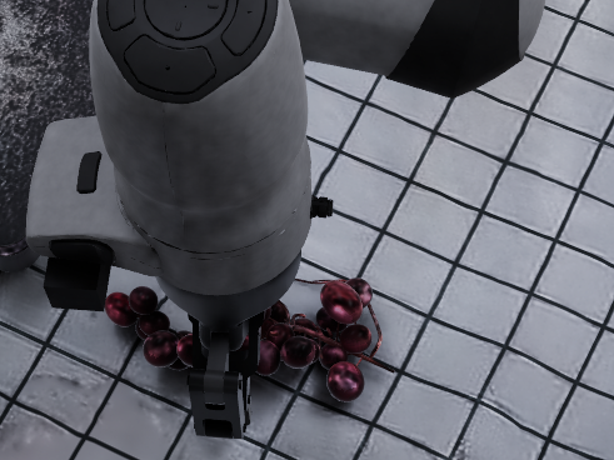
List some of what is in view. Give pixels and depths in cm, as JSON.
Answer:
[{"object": "dark red grapes", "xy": [296, 336], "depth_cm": 88.4}]

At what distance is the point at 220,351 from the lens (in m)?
0.80

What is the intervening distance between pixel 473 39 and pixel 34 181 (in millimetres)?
221

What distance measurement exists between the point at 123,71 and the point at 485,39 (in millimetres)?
155

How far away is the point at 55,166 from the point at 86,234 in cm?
4.2

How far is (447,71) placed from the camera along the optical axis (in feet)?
2.22

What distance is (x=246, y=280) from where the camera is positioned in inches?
28.92

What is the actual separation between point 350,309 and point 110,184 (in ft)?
0.68

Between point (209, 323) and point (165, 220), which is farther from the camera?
point (209, 323)

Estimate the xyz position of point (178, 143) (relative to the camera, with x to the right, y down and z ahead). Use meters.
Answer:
(-0.050, -0.033, 0.621)

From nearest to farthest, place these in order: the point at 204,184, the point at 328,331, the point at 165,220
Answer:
the point at 204,184 → the point at 165,220 → the point at 328,331

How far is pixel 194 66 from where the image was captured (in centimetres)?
60.1

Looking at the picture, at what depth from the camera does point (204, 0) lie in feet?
1.99

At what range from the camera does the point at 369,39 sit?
2.219 ft

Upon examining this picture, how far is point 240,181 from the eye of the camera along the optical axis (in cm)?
65.1

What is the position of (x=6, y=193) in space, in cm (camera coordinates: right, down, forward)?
(-18.1, -2.2, 97.3)

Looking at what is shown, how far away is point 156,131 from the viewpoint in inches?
24.34

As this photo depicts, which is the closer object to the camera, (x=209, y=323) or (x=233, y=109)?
(x=233, y=109)
